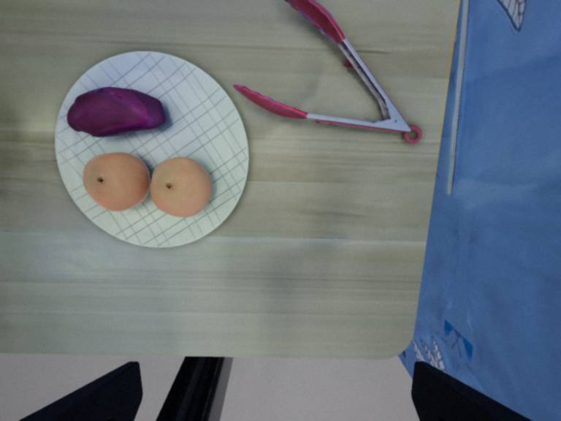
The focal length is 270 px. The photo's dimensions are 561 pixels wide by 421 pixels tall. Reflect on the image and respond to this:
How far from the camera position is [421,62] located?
35.3cm

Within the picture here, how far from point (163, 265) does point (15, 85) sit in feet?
0.980

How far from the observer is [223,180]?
1.226 feet

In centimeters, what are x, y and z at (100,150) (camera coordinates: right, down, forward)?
(-24.1, -8.0, 36.5)

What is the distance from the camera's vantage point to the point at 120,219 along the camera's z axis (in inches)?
15.00

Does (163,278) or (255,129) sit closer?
(255,129)

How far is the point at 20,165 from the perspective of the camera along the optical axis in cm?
37.0

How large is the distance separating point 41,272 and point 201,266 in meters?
0.235

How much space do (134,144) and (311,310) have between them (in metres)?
0.345

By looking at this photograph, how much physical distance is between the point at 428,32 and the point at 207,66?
0.932ft

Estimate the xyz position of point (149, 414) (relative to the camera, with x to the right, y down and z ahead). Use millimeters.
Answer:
(-636, 990, 1323)

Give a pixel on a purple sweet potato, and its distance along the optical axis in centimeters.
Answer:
(135, 115), 31.6 centimeters

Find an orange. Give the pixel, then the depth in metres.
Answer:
[174,186], 0.314 metres

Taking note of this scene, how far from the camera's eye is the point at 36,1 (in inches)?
13.14

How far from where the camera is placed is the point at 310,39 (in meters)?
0.346

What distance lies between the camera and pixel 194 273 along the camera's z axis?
15.88 inches

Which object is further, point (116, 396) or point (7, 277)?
point (7, 277)

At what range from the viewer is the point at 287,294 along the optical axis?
0.411m

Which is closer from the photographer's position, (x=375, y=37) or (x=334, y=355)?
(x=375, y=37)
